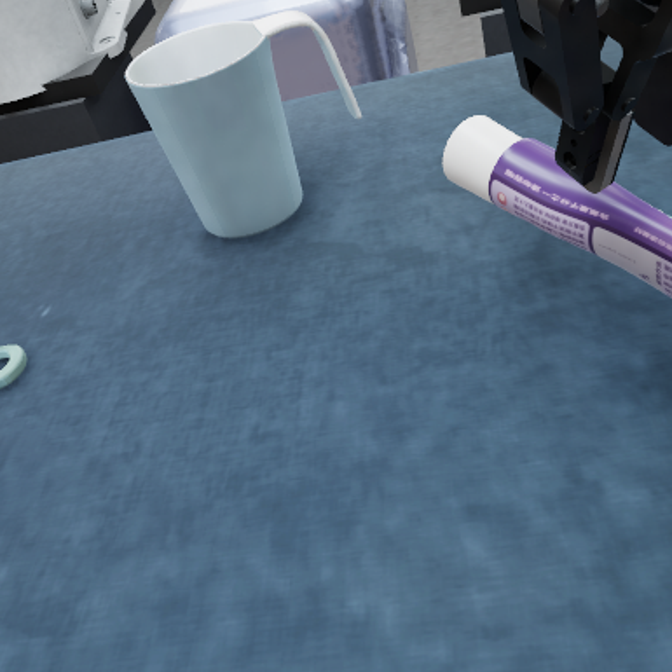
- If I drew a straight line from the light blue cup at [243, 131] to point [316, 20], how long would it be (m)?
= 0.342
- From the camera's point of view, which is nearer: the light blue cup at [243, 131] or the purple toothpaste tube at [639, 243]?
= purple toothpaste tube
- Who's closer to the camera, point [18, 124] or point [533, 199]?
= point [533, 199]
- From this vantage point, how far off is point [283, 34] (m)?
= 0.760
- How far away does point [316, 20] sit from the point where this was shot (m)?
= 0.750
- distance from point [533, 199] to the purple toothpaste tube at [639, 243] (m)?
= 0.053
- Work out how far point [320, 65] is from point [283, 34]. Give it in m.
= 0.043
